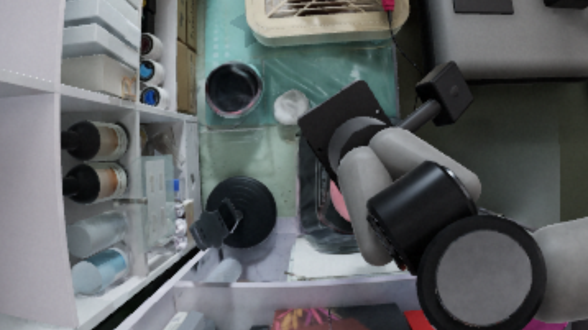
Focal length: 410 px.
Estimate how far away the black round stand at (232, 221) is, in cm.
65.0
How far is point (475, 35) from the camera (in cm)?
82.5
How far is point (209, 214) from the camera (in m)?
0.40
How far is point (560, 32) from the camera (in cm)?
81.9
